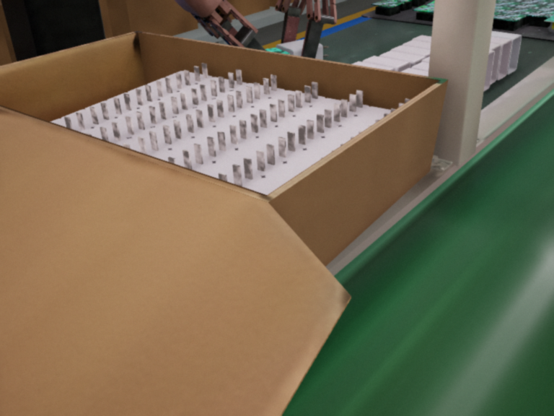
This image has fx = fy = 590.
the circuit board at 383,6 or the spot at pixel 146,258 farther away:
The circuit board at 383,6
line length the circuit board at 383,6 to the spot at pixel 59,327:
981 mm
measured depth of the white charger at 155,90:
625 mm
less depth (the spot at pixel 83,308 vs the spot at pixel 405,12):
The spot at pixel 83,308
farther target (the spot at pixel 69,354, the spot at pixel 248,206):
The spot at pixel 248,206
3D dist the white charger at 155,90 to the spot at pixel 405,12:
675 mm
